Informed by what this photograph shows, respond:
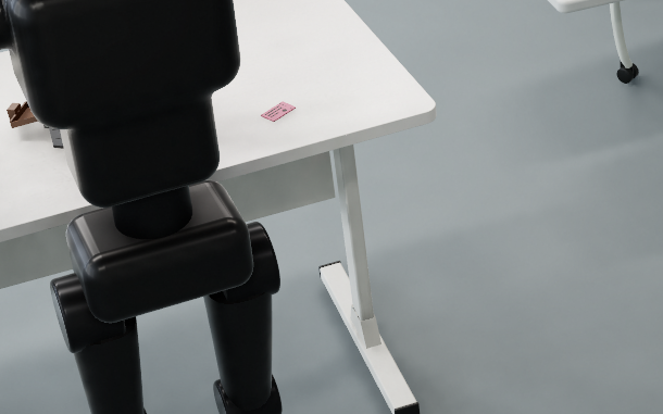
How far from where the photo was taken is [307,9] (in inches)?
128.92

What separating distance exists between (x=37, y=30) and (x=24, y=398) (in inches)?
57.75

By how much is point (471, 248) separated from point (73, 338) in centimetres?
141.8

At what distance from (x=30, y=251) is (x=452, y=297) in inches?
38.50

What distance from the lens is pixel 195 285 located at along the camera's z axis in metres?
2.608

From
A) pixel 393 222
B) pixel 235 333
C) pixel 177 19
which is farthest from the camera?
pixel 393 222

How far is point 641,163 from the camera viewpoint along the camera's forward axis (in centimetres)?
402.5

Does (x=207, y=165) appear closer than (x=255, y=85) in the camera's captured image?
Yes

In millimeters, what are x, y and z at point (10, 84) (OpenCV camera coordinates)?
(-608, -232, 3160)

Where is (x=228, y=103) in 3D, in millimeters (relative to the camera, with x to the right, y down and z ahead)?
(-186, -187, 3020)

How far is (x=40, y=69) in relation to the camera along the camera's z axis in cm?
231.3

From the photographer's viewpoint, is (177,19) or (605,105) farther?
(605,105)

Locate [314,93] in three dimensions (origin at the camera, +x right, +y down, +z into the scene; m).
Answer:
(-0.030, -0.205, 3.016)

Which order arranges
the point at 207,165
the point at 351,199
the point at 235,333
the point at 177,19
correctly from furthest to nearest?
the point at 351,199
the point at 235,333
the point at 207,165
the point at 177,19

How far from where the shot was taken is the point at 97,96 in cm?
236.0

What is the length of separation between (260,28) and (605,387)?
1014mm

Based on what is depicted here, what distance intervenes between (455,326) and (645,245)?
500 millimetres

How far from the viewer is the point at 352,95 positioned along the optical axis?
2.999 meters

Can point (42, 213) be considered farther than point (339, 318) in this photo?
No

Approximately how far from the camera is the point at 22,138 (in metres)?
2.998

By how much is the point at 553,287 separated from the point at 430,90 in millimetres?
894

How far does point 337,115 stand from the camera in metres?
2.949

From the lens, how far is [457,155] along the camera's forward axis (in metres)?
4.136
